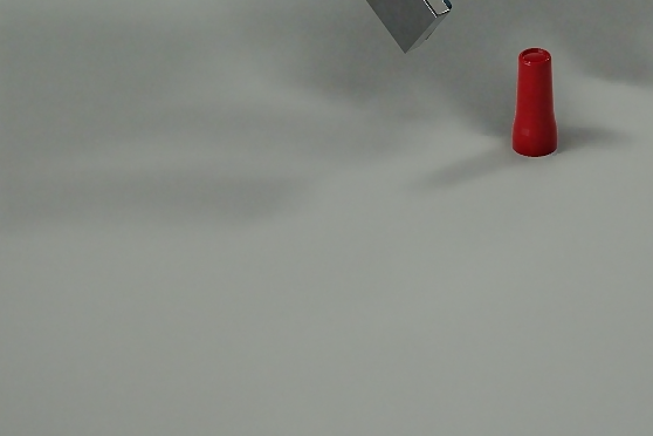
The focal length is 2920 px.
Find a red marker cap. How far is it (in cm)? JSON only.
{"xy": [538, 107], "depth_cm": 89.0}
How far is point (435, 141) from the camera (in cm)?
90.6
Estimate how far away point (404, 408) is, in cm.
78.7
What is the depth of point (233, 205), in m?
0.88
